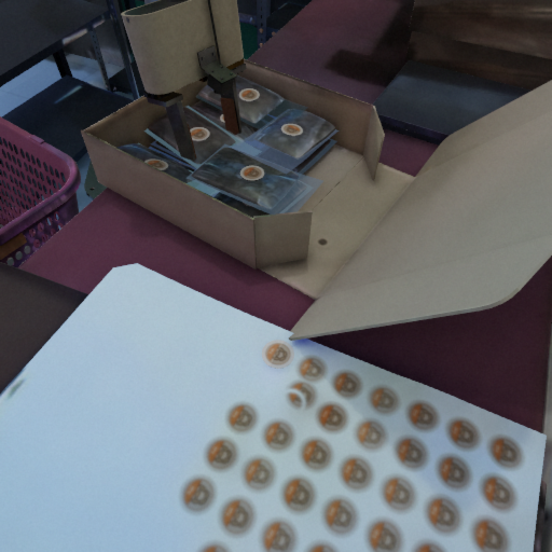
Q: Which has the lower depth value, the snack bag seen at (x=279, y=136) or pixel (x=220, y=367)?
A: It's pixel (x=220, y=367).
Q: what's the real distance the snack bag seen at (x=279, y=136) to the pink plastic basket seen at (x=61, y=201)
Use inches.
A: 14.1 in
Q: Looking at this photo, what's the depth of the pink plastic basket seen at (x=61, y=201), in inches?
A: Roughly 28.7 in.
Q: depth from camera for pixel (x=53, y=242)
Use inches.
A: 25.0 in.
Q: What's the camera depth reading for pixel (x=207, y=534), in inches?
A: 14.9 in, roughly.
